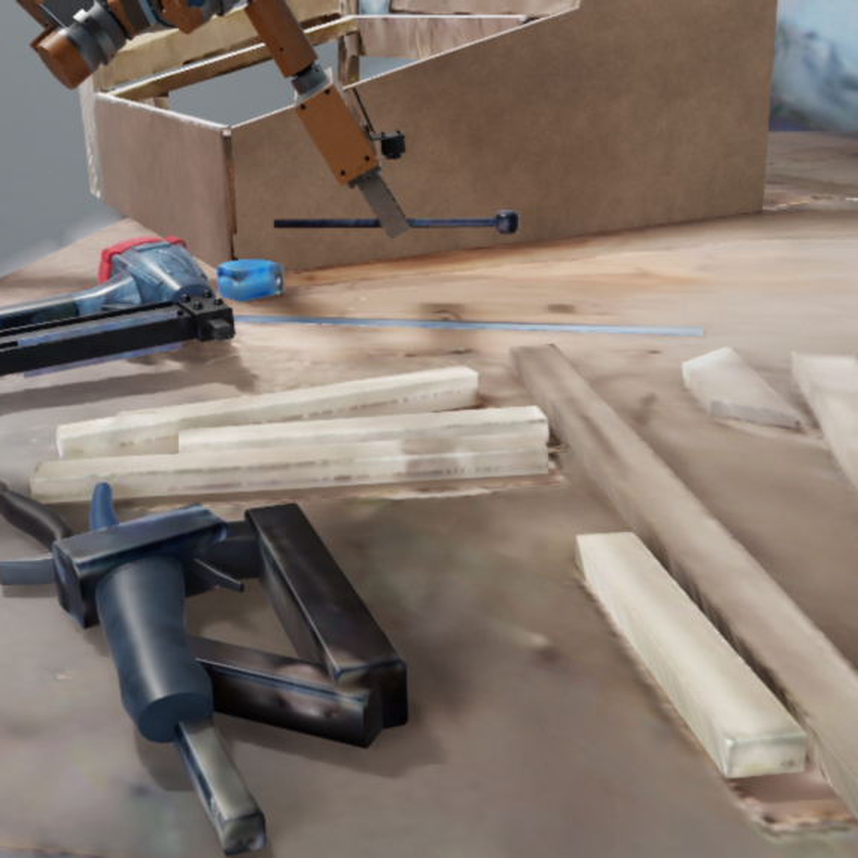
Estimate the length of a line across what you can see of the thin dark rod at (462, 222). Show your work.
Real size ≈ 11.5 cm
Opposite edges: (408, 222), (519, 222)
Size in the image = 519 - 408 = 111 px
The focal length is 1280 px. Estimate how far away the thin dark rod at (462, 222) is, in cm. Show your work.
Distance from the camera = focal length · real size / size in the image = 1280 · 11.5 / 111 = 132.6 cm
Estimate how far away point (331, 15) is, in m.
2.088
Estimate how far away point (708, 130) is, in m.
1.727
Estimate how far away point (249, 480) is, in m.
0.872
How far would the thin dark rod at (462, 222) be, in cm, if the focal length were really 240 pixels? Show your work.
Distance from the camera = focal length · real size / size in the image = 240 · 11.5 / 111 = 24.9 cm
